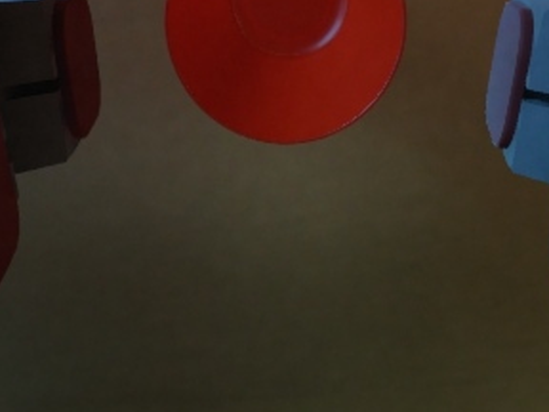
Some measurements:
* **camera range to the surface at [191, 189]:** 11.8 inches
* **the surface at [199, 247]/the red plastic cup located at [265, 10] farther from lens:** The surface at [199, 247]
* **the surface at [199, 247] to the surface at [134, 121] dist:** 3.2 inches
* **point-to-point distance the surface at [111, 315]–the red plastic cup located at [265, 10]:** 8.0 inches
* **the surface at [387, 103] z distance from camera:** 10.7 inches
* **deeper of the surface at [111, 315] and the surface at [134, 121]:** The surface at [111, 315]
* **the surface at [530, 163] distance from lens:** 4.5 inches
